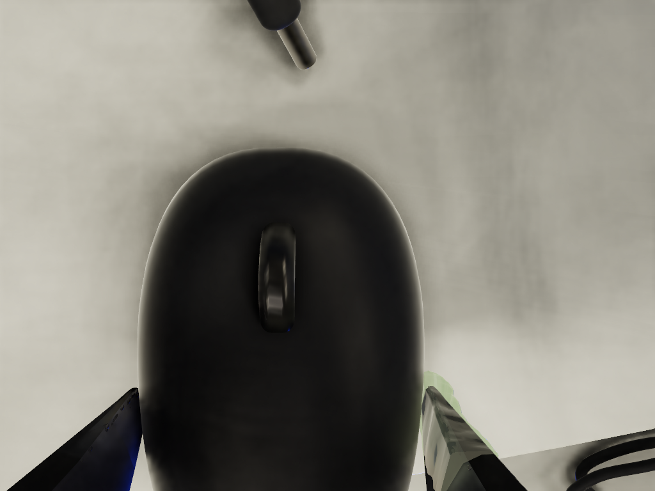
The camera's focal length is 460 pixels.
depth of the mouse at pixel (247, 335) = 8.1 cm.
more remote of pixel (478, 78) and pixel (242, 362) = Pixel (478, 78).
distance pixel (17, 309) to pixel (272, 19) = 9.7 cm.
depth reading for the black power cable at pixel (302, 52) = 9.5 cm.
